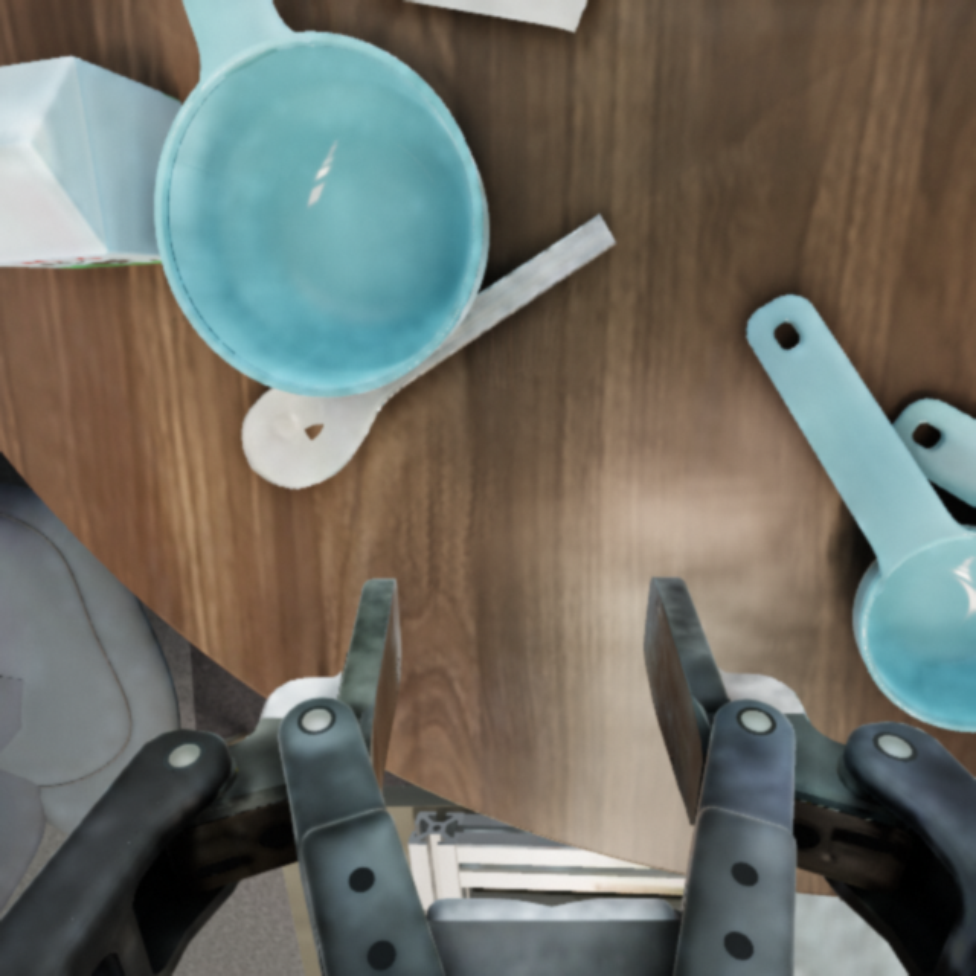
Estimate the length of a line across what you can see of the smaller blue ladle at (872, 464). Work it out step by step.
Real size ≈ 13.5 cm
Edges: (819, 315), (968, 731)
Apparent size = √((968 - 819)² + (731 - 315)²) = 442 px
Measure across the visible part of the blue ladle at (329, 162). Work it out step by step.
Real size ≈ 9.3 cm
Edges: (294, 394), (349, 36)
Apparent size = √((349 - 294)² + (394 - 36)²) = 362 px
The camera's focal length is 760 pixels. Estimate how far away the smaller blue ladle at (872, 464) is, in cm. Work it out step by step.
Distance from the camera = focal length × real size / apparent size = 760 × 13.5 / 442 = 23.2 cm
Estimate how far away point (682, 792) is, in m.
0.131
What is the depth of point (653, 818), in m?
0.298
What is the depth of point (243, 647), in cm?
30.7
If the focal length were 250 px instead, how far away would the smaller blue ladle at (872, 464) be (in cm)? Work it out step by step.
Distance from the camera = focal length × real size / apparent size = 250 × 13.5 / 442 = 7.6 cm
